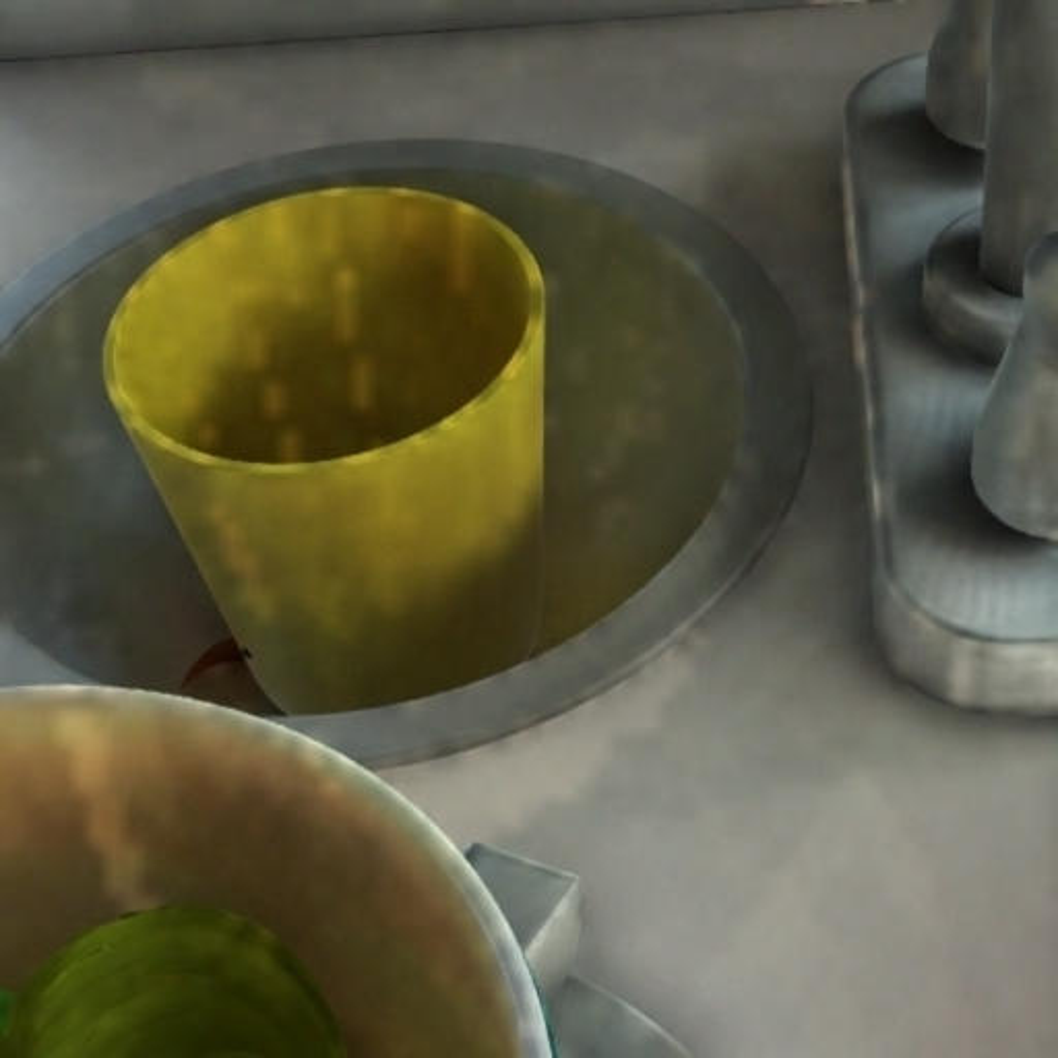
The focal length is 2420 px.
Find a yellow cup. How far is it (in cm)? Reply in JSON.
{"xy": [348, 385], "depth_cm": 46.9}
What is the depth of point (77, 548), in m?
0.469
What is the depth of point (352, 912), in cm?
27.8
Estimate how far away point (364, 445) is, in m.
0.477
